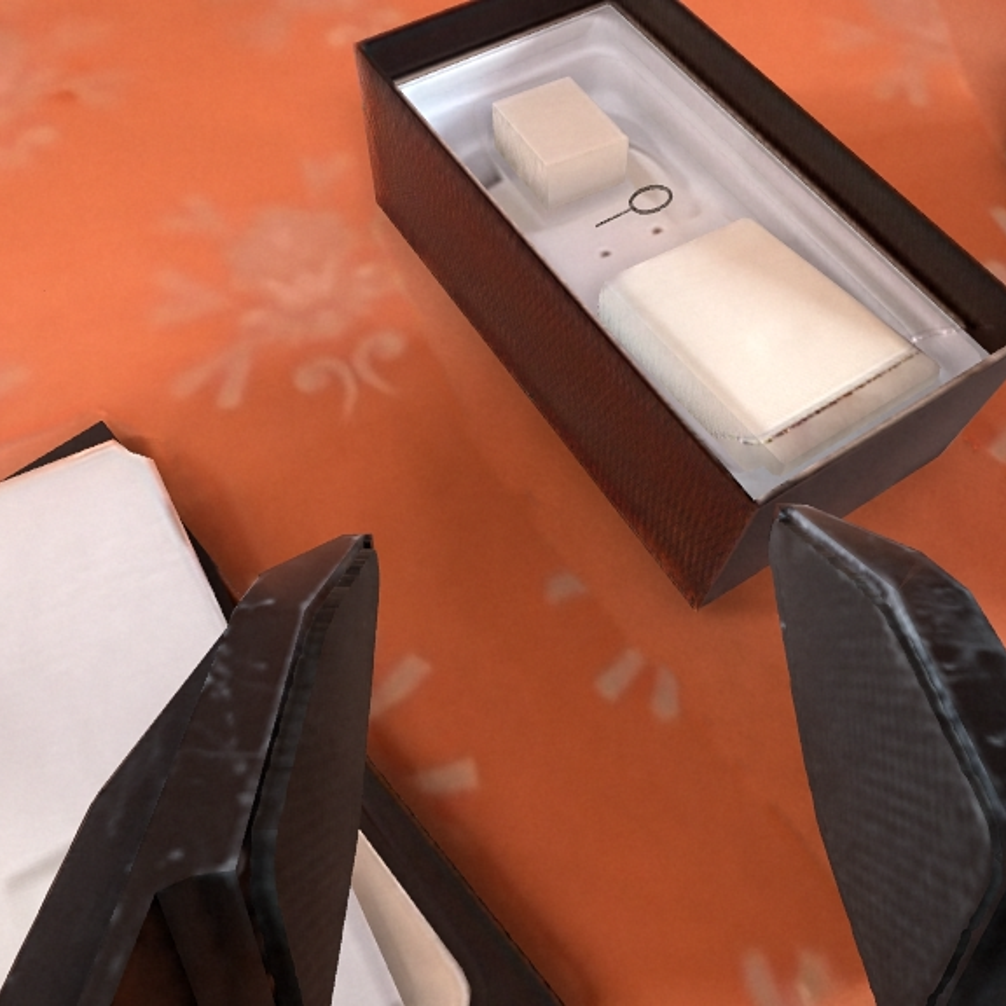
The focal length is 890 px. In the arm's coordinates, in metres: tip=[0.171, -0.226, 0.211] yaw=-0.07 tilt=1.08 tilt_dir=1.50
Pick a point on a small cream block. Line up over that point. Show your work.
Small cream block: pixel (565, 123)
Going straight down, the gripper lands at: (528, 770)
Gap right in the picture ~ 0.010 m
Gap up in the picture ~ 0.182 m
Picture right, in the arm's axes = (cos(yaw), sin(yaw)) = (cos(-0.07), sin(-0.07)) = (0.998, -0.070)
Picture up, in the arm's axes = (-sin(yaw), cos(yaw)) = (0.070, 0.998)
Move = gap right * picture right + gap up * picture up = 0.010 * (0.998, -0.070) + 0.182 * (0.070, 0.998) = (0.023, 0.181) m
Target = tip + move = (0.171, -0.226) + (0.023, 0.181) = (0.194, -0.045) m
Length of the move = sqrt(0.023**2 + 0.181**2) = 0.182 m
Already lined up (within 0.02 m)? 0.182 >= 0.02, so no
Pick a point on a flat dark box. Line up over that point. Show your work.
Flat dark box: pixel (486, 938)
Going straight down, the gripper lands at: (528, 770)
Gap right in the picture ~ -0.009 m
Gap up in the picture ~ -0.038 m
Picture right, in the arm's axes = (cos(yaw), sin(yaw)) = (cos(-0.07), sin(-0.07)) = (0.998, -0.070)
Picture up, in the arm's axes = (-sin(yaw), cos(yaw)) = (0.070, 0.998)
Move = gap right * picture right + gap up * picture up = -0.009 * (0.998, -0.070) + (-0.038) * (0.070, 0.998) = (-0.012, -0.037) m
Target = tip + move = (0.171, -0.226) + (-0.012, -0.037) = (0.159, -0.263) m
Length of the move = sqrt((-0.012)**2 + (-0.037)**2) = 0.039 m
Already lined up (within 0.02 m)? 0.039 >= 0.02, so no
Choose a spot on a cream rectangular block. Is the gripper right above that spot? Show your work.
Cream rectangular block: pixel (744, 297)
Going straight down, the gripper lands at: (528, 770)
Gap right in the picture ~ 0.058 m
Gap up in the picture ~ 0.116 m
Picture right, in the arm's axes = (cos(yaw), sin(yaw)) = (cos(-0.07), sin(-0.07)) = (0.998, -0.070)
Picture up, in the arm's axes = (-sin(yaw), cos(yaw)) = (0.070, 0.998)
Move = gap right * picture right + gap up * picture up = 0.058 * (0.998, -0.070) + 0.116 * (0.070, 0.998) = (0.066, 0.112) m
Target = tip + move = (0.171, -0.226) + (0.066, 0.112) = (0.237, -0.114) m
Length of the move = sqrt(0.066**2 + 0.112**2) = 0.130 m
Lined up (within 0.02 m)? 0.130 >= 0.02, so no
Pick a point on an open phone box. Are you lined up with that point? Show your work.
Open phone box: pixel (512, 315)
Going straight down, the gripper lands at: (528, 770)
Gap right in the picture ~ -0.004 m
Gap up in the picture ~ 0.121 m
Picture right, in the arm's axes = (cos(yaw), sin(yaw)) = (cos(-0.07), sin(-0.07)) = (0.998, -0.070)
Picture up, in the arm's axes = (-sin(yaw), cos(yaw)) = (0.070, 0.998)
Move = gap right * picture right + gap up * picture up = -0.004 * (0.998, -0.070) + 0.121 * (0.070, 0.998) = (0.004, 0.121) m
Target = tip + move = (0.171, -0.226) + (0.004, 0.121) = (0.175, -0.105) m
Length of the move = sqrt(0.004**2 + 0.121**2) = 0.121 m
Lined up (within 0.02 m)? 0.121 >= 0.02, so no
